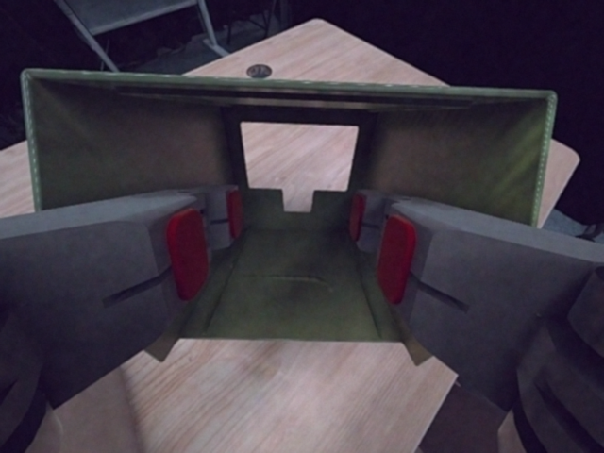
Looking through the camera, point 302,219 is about 20.7 centimeters away.
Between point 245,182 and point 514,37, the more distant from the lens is point 514,37.
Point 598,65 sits 63.5 centimeters from the camera.
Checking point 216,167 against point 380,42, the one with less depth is point 216,167.
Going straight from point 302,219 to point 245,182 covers 7.2 centimeters.
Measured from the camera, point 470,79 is 89.3 centimeters away.
